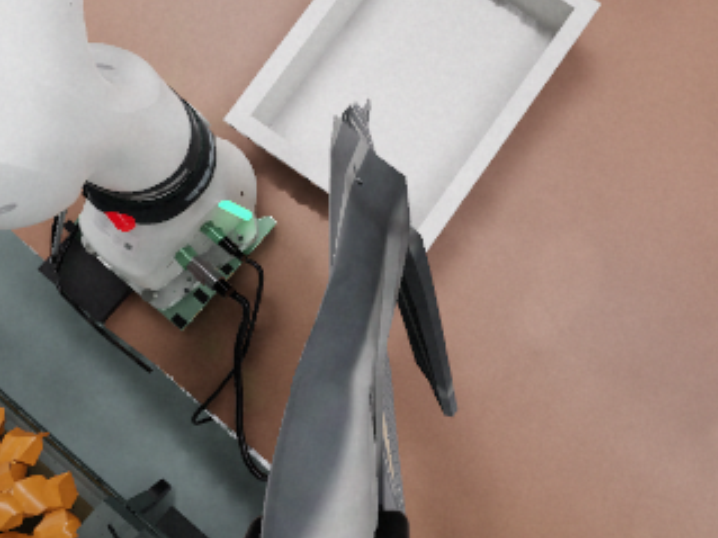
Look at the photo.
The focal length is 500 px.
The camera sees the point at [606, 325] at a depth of 606 mm.
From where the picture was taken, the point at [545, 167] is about 645 mm away.
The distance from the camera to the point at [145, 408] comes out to 1384 mm.
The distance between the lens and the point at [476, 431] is 595 mm.
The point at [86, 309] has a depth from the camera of 638 mm.
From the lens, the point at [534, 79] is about 603 mm away.
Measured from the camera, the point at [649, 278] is 612 mm away.
